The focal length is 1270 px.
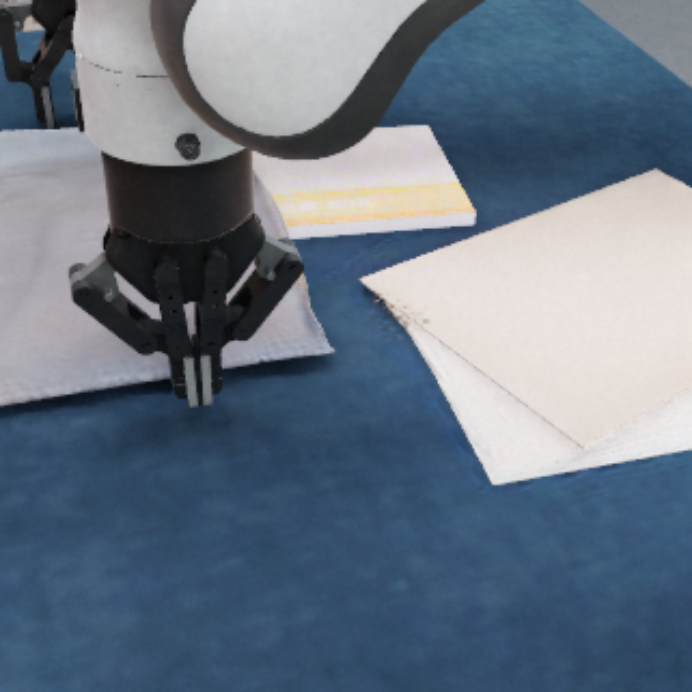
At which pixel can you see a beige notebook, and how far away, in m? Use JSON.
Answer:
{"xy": [600, 274], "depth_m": 0.877}

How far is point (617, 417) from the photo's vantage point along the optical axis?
0.750 meters

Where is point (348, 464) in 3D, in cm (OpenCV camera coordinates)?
(0.2, 6.7, 72.5)

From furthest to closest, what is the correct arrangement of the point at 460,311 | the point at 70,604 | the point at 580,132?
the point at 580,132
the point at 460,311
the point at 70,604

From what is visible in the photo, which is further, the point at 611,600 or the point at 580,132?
the point at 580,132

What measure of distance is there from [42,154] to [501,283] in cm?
37.3

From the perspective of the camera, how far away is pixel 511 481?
28.10 inches

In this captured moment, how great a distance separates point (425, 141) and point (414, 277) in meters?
0.196

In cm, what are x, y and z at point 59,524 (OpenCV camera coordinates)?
(-15.0, 9.4, 68.5)

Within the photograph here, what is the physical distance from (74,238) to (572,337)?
341 millimetres

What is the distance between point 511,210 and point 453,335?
0.183m

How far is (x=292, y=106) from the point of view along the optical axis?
0.479 m

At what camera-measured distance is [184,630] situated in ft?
2.055

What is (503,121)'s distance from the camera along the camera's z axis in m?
1.082

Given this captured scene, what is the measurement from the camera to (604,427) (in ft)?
2.435

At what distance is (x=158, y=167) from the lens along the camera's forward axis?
24.46 inches

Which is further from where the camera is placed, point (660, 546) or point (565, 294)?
point (565, 294)

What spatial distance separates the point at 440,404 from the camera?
770mm
